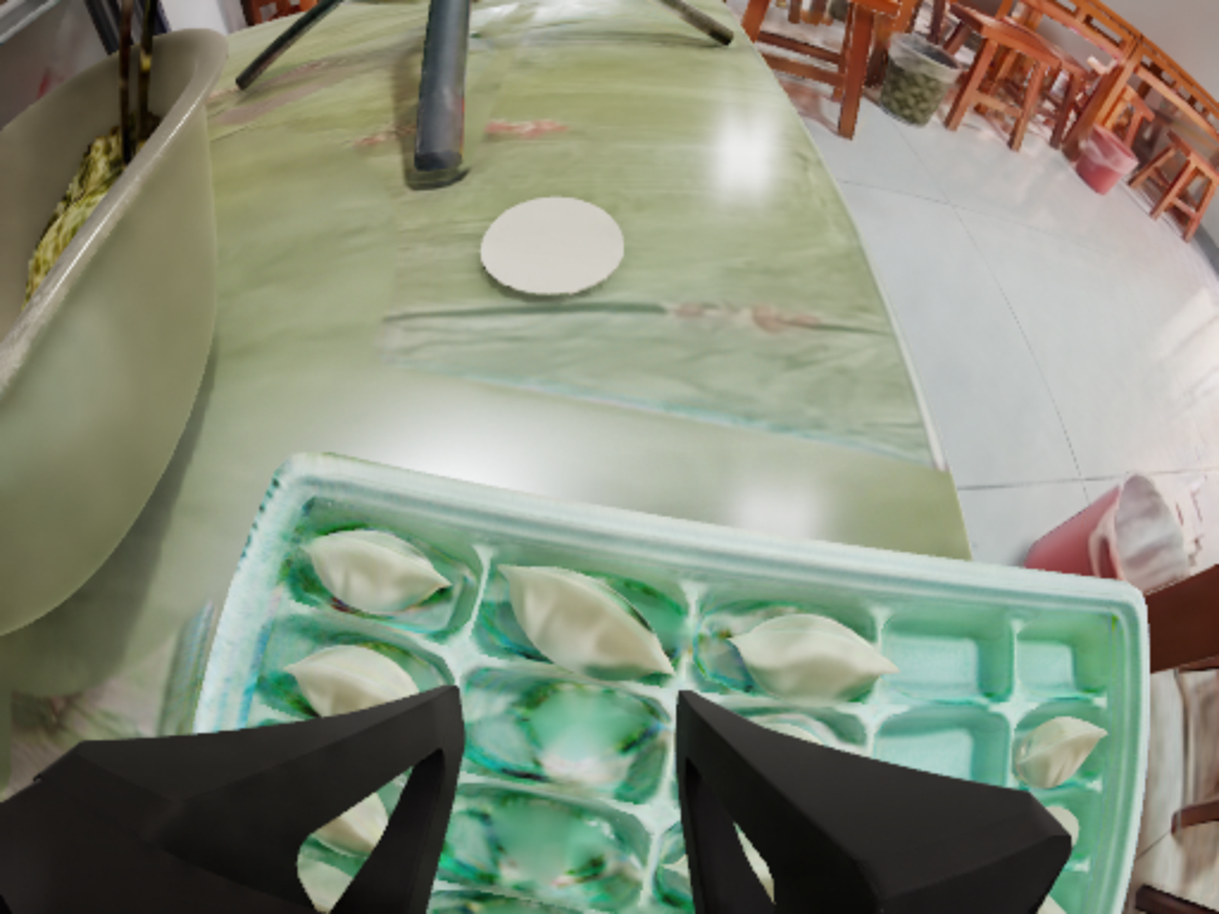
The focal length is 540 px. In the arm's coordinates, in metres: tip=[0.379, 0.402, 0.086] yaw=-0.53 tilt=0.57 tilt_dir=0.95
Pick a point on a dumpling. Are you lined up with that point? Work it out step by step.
Dumpling: pixel (572, 610)
Spot straight below the gripper: (571, 710)
Gap right in the picture ~ 0.001 m
Gap up in the picture ~ 0.027 m
Picture right, in the arm's axes = (cos(yaw), sin(yaw)) = (cos(-0.53), sin(-0.53)) = (0.863, -0.506)
Picture up, in the arm's axes = (-sin(yaw), cos(yaw)) = (0.506, 0.863)
Move = gap right * picture right + gap up * picture up = 0.001 * (0.863, -0.506) + 0.027 * (0.506, 0.863) = (0.015, 0.023) m
New position = tip + move = (0.379, 0.402) + (0.015, 0.023) = (0.394, 0.425) m
Distance to move = sqrt(0.015**2 + 0.023**2) = 0.027 m
Lined up (within 0.02 m)? 0.027 >= 0.02, so no
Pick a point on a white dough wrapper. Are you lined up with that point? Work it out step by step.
White dough wrapper: pixel (553, 258)
Spot straight below the gripper: (571, 710)
Gap right in the picture ~ -0.013 m
Gap up in the picture ~ 0.182 m
Picture right, in the arm's axes = (cos(yaw), sin(yaw)) = (cos(-0.53), sin(-0.53)) = (0.863, -0.506)
Picture up, in the arm's axes = (-sin(yaw), cos(yaw)) = (0.506, 0.863)
Move = gap right * picture right + gap up * picture up = -0.013 * (0.863, -0.506) + 0.182 * (0.506, 0.863) = (0.081, 0.164) m
New position = tip + move = (0.379, 0.402) + (0.081, 0.164) = (0.460, 0.566) m
Distance to move = sqrt(0.081**2 + 0.164**2) = 0.183 m
Lined up (within 0.02 m)? 0.183 >= 0.02, so no
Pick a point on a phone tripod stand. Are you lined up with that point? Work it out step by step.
Phone tripod stand: pixel (451, 53)
Spot straight below the gripper: (571, 710)
Gap right in the picture ~ -0.081 m
Gap up in the picture ~ 0.316 m
Picture right, in the arm's axes = (cos(yaw), sin(yaw)) = (cos(-0.53), sin(-0.53)) = (0.863, -0.506)
Picture up, in the arm's axes = (-sin(yaw), cos(yaw)) = (0.506, 0.863)
Move = gap right * picture right + gap up * picture up = -0.081 * (0.863, -0.506) + 0.316 * (0.506, 0.863) = (0.090, 0.314) m
New position = tip + move = (0.379, 0.402) + (0.090, 0.314) = (0.469, 0.716) m
Distance to move = sqrt(0.090**2 + 0.314**2) = 0.327 m
Lined up (within 0.02 m)? 0.327 >= 0.02, so no
